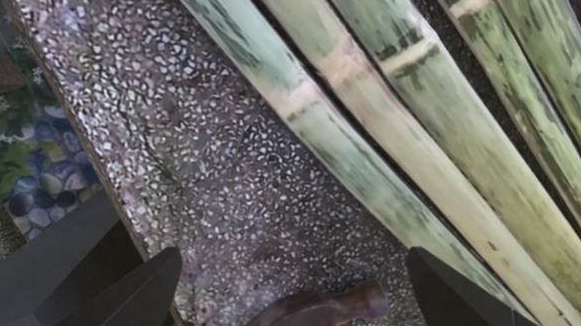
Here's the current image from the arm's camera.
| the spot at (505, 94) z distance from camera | 7.3 inches. |
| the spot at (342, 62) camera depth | 6.3 inches. |
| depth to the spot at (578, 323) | 9.3 inches. |
